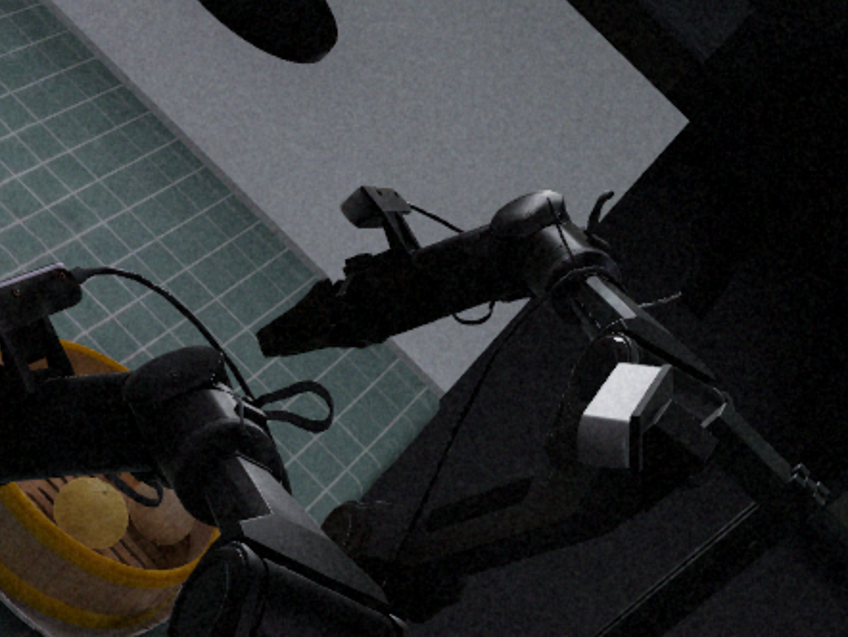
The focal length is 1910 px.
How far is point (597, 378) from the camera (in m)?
1.200
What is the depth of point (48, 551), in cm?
130.3
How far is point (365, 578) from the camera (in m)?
0.870
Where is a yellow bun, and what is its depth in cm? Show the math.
Pixel: (104, 515)
Edges: (59, 492), (124, 531)
Size in the image = sqrt((124 - 59)**2 + (531 - 492)**2) = 76 px
Real size ~ 5.4 cm
Depth = focal length * real size / size in the image = 1910 * 5.4 / 76 = 135.7 cm
